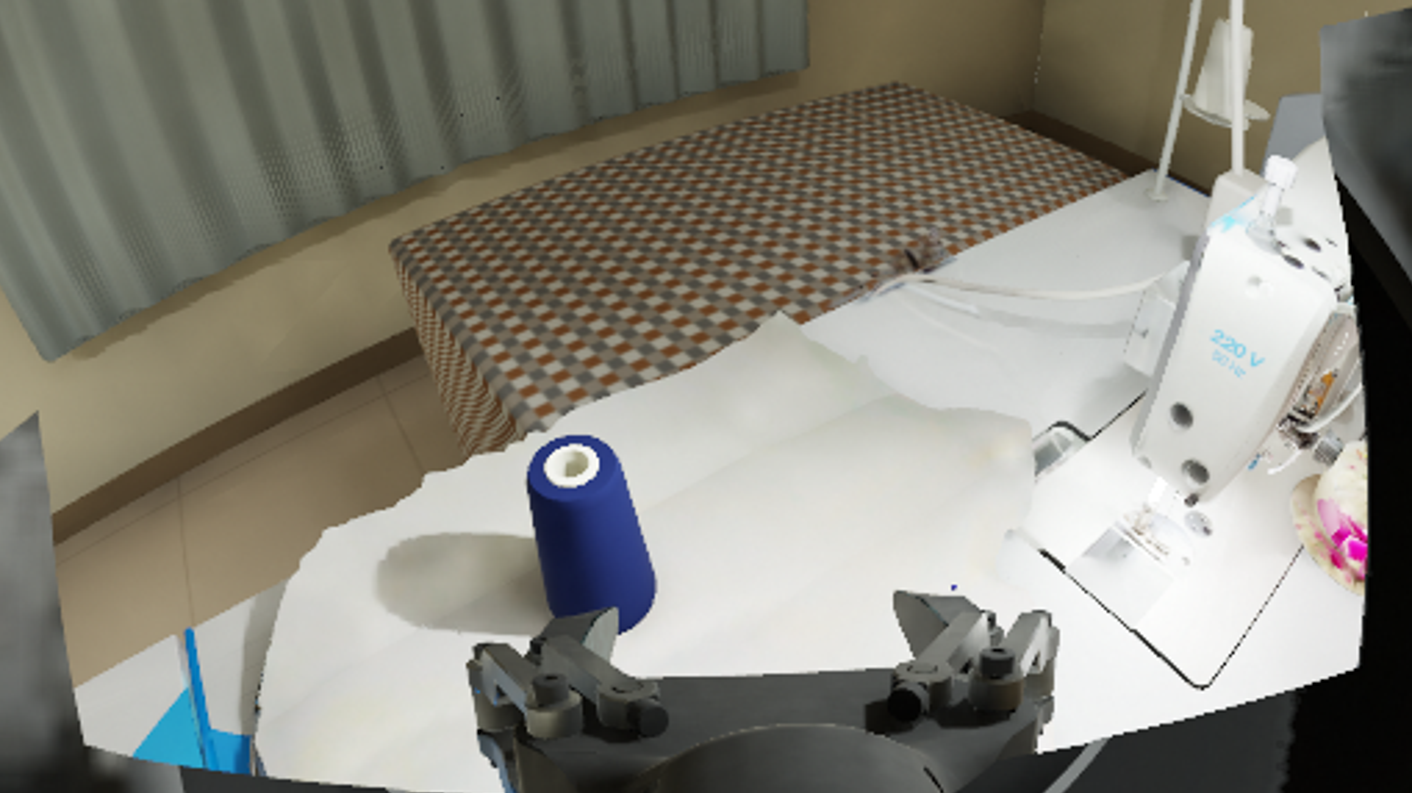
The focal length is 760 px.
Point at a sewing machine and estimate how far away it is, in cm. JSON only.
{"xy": [1230, 414], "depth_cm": 31.7}
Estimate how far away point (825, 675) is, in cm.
14.4
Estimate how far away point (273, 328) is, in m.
1.675
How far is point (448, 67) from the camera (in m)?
1.513
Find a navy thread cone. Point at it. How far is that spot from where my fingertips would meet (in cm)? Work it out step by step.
Where the fingertips would meet: at (755, 604), depth: about 23.8 cm
Navy thread cone: at (572, 528), depth: about 32.7 cm
Forward = object depth - fingertip depth = 32.7 - 23.8 = 8.9 cm
Right of the fingertips: about -7.1 cm
Down from the fingertips: about -1.6 cm
Total distance = sqrt(forward^2 + right^2 + down^2) = sqrt(8.9^2 + (-7.1)^2 + (-1.6)^2) = 11.5 cm
